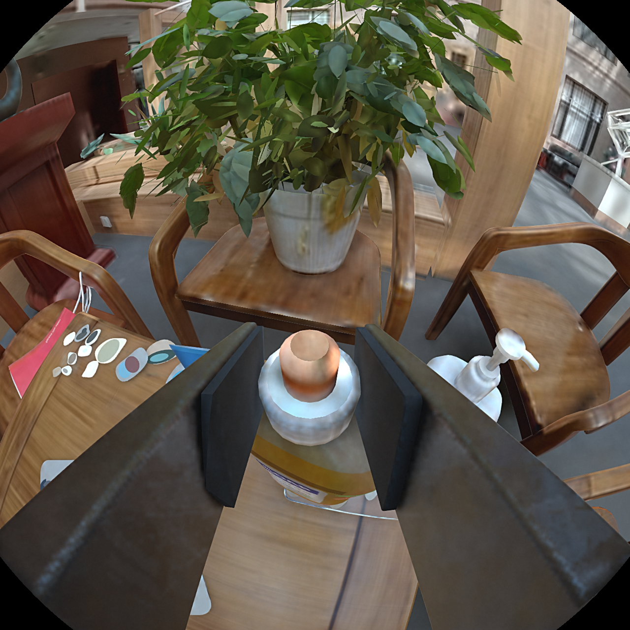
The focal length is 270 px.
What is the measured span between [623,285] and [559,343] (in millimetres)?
384

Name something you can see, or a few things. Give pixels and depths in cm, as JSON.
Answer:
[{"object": "chair", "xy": [569, 336], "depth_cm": 62.8}, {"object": "green plant", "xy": [298, 177], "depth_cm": 43.8}]

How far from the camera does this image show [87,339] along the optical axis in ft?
1.243

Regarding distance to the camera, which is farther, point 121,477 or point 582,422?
point 582,422

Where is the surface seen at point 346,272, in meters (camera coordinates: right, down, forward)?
(0.091, -0.123, 0.789)

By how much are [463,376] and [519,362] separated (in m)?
0.553

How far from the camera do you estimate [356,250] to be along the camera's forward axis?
86.4 cm

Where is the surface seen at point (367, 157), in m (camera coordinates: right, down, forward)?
(0.116, -0.348, 0.529)

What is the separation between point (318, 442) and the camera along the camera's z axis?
0.080m

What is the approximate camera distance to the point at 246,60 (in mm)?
478

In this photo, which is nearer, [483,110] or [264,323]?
[483,110]

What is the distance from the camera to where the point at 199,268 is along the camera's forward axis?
789 millimetres

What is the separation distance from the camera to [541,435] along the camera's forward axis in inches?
16.57

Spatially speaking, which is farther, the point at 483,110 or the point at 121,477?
the point at 483,110

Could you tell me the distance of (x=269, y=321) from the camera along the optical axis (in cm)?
72.7

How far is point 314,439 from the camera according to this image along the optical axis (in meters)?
0.077

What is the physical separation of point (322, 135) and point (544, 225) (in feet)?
3.020

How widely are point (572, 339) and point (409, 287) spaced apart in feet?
2.214
